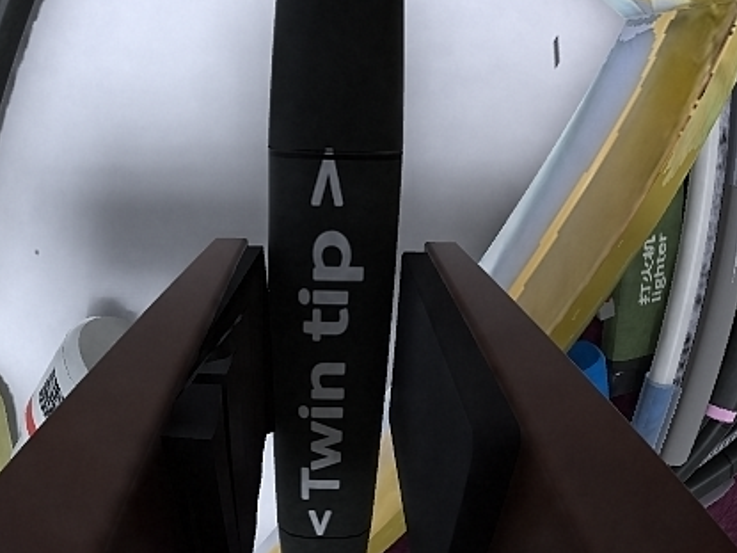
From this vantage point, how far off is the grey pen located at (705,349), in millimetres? 137 mm
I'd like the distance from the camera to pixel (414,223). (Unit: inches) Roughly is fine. 5 in
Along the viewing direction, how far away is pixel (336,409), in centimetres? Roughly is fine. 6 cm
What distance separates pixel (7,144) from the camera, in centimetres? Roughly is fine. 11 cm
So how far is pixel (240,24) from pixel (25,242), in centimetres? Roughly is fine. 9 cm
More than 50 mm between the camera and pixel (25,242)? yes
